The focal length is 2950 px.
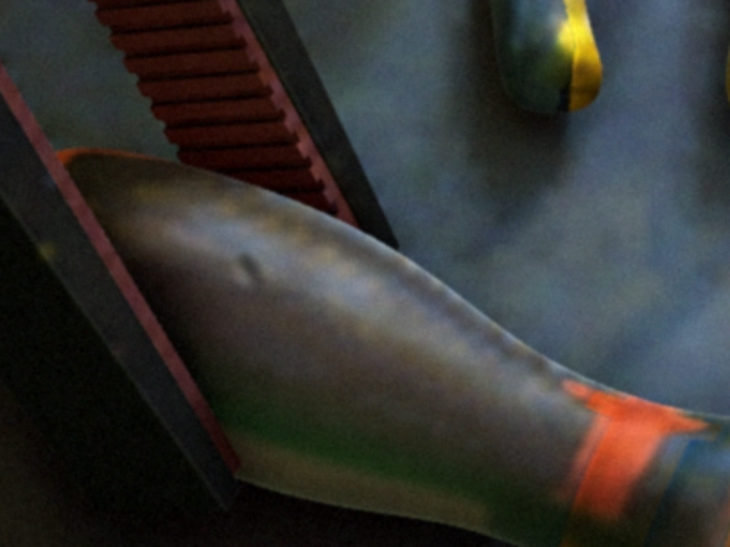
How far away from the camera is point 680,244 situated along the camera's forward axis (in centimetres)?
43.2

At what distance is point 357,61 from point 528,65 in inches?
1.28

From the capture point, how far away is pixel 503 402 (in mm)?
374

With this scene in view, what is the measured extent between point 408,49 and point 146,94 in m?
0.069

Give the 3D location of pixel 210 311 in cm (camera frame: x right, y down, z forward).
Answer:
(-2.0, 0.5, 37.6)

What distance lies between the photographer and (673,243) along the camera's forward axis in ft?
1.417

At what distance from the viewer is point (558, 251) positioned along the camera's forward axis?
1.411 ft

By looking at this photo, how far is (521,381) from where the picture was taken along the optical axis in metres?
0.376

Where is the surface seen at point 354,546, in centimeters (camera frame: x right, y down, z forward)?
(-0.1, 3.6, 39.4)

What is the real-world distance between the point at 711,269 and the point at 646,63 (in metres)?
0.043

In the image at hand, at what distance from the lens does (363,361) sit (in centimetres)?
37.4

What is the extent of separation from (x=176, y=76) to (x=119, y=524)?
0.061m

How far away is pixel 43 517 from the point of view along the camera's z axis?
0.395m

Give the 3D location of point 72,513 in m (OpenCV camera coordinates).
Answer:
(-0.039, 0.032, 0.396)

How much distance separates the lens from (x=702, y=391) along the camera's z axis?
41.3 cm

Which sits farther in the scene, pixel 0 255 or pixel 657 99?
pixel 657 99

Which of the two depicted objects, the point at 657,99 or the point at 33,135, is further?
the point at 657,99

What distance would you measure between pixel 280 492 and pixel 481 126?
8.2cm

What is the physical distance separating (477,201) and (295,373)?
71mm

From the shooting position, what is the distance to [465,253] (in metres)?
0.429
